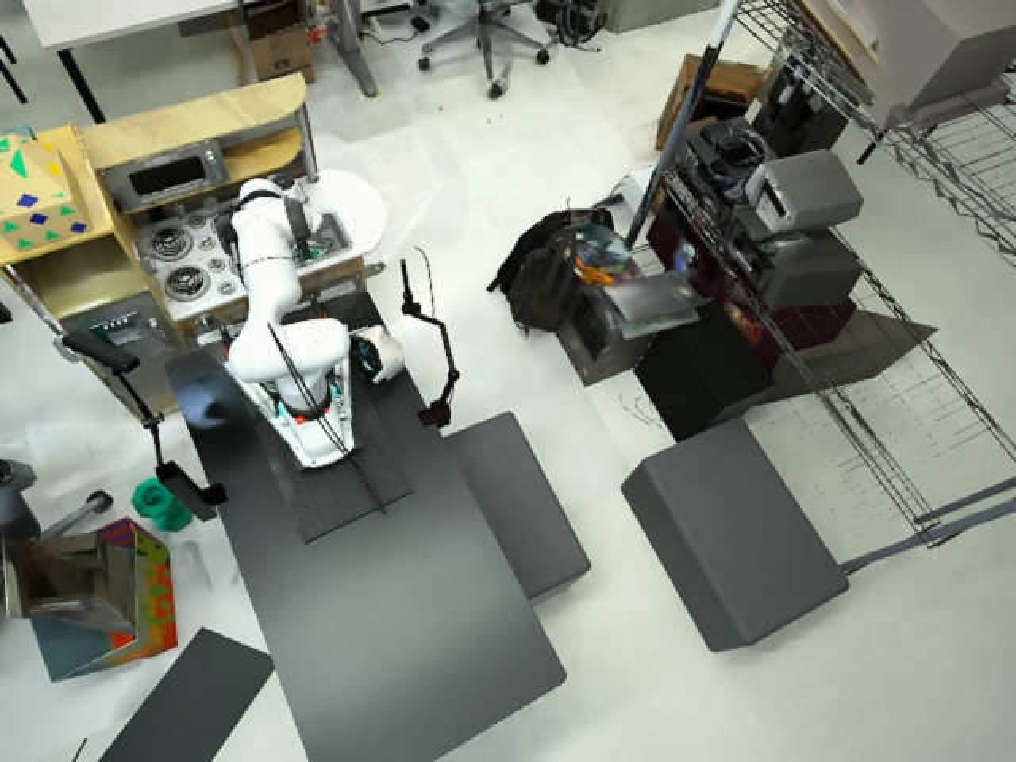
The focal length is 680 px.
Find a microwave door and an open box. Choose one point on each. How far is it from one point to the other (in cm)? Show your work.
Microwave door: pixel (183, 178), depth ≈ 195.6 cm
Open box: pixel (91, 580), depth ≈ 209.5 cm
Offset in the image plane ≈ 124.6 cm
Depth offset = 209.5 − 195.6 = 13.9 cm
Distance = √(offset in the image plane² + depth offset²) = √(124.6² + 13.9²) = 125.4 cm
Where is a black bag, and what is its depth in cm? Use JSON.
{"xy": [540, 294], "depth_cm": 258.1}
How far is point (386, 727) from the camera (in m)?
1.542
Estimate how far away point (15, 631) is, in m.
2.164
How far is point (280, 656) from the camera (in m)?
1.581
